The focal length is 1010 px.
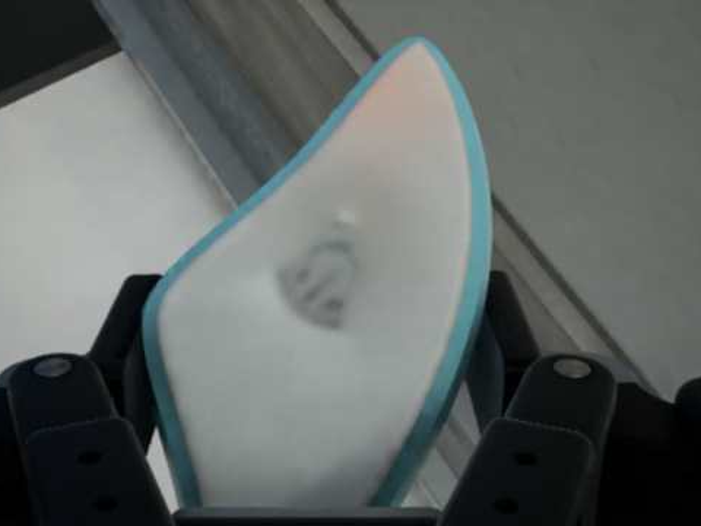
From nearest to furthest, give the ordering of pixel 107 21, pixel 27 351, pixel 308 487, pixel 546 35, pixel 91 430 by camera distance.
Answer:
pixel 91 430 < pixel 308 487 < pixel 546 35 < pixel 27 351 < pixel 107 21

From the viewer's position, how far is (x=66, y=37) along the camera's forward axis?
1.467 m

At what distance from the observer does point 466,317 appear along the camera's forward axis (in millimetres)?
155

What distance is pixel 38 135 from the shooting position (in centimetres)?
50.7

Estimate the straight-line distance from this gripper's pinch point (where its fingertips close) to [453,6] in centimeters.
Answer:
16.3

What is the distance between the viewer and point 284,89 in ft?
1.351

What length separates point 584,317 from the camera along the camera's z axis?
29.1 centimetres

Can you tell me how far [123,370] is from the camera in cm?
14.2

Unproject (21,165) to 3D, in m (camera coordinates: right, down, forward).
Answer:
(-0.164, -0.048, 0.502)

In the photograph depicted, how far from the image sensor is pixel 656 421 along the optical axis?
0.132 metres

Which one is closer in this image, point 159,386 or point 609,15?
point 159,386

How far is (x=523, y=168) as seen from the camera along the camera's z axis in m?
0.298

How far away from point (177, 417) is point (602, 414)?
0.202ft

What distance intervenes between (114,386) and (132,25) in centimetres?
37.0

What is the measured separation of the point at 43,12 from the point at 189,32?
43.29 inches

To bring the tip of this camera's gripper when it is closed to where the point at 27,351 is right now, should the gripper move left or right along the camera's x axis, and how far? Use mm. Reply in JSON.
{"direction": "left", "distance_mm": 146}

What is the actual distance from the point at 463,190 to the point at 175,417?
5.6 centimetres

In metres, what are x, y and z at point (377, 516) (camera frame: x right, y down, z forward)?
(0.003, 0.027, 0.109)

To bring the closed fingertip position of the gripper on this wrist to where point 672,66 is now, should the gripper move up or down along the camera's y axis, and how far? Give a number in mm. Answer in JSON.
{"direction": "up", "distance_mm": 68}

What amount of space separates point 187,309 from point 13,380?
0.097 ft

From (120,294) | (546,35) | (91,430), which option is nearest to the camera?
(91,430)

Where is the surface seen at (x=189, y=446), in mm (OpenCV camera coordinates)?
(-23, 26, 145)

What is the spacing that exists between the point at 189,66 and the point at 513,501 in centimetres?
41.6

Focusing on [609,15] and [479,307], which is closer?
[479,307]

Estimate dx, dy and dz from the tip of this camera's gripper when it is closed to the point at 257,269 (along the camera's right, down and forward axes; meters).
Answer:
(-0.008, -0.008, -0.030)

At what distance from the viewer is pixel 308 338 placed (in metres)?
0.150

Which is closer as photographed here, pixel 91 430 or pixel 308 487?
pixel 91 430
